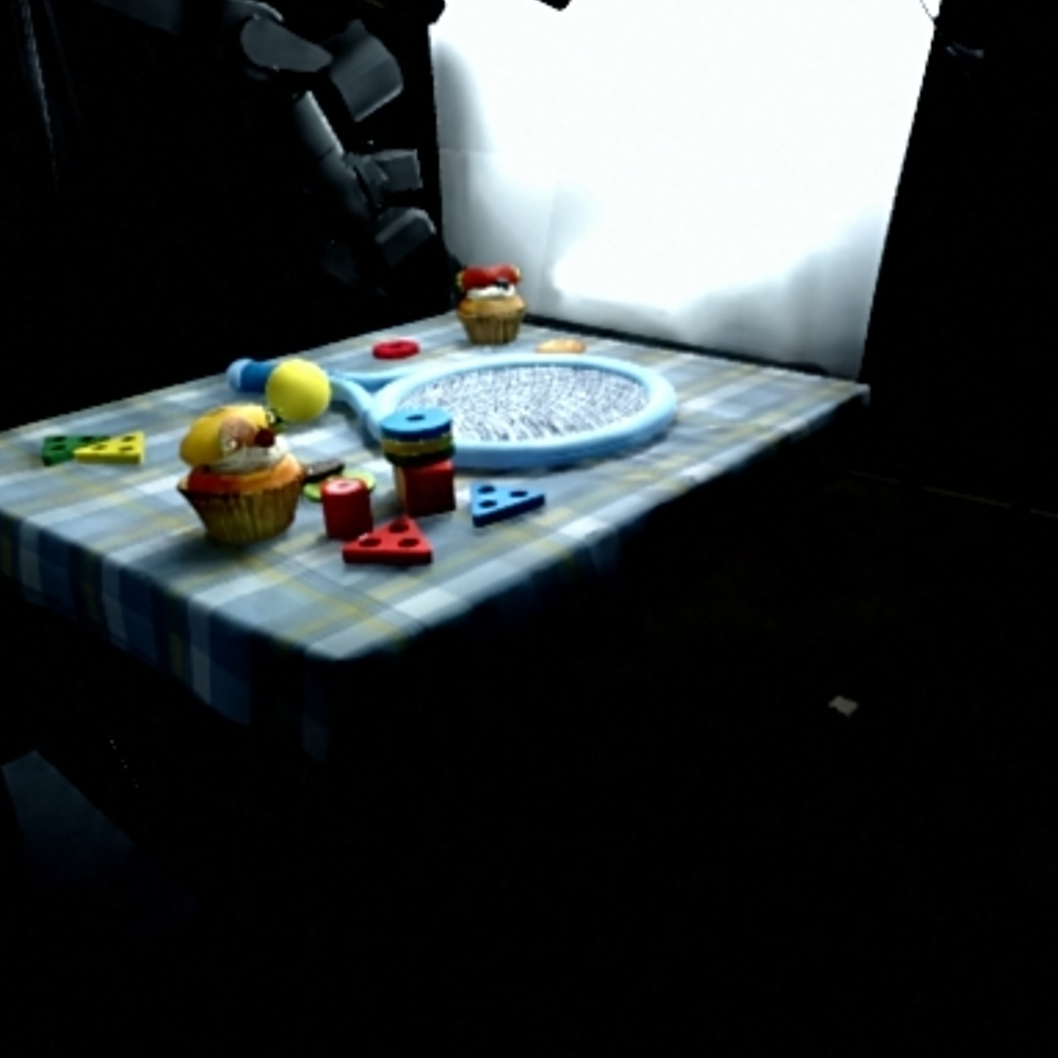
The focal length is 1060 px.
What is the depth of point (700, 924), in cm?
131.7
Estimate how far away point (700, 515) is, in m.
0.68
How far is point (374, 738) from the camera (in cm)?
51.0
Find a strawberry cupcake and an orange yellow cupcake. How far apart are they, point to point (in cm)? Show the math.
Strawberry cupcake: pixel (479, 316), depth ≈ 98.1 cm
Orange yellow cupcake: pixel (236, 476), depth ≈ 59.8 cm
Difference across the image ≈ 18.6 cm
Depth difference = 98.1 − 59.8 = 38.3 cm
Straight-line distance = √(difference across the image² + depth difference²) = √(18.6² + 38.3²) = 42.6 cm
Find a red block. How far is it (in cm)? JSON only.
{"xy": [418, 482], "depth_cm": 63.1}
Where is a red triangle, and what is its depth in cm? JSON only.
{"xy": [407, 542], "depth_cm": 59.1}
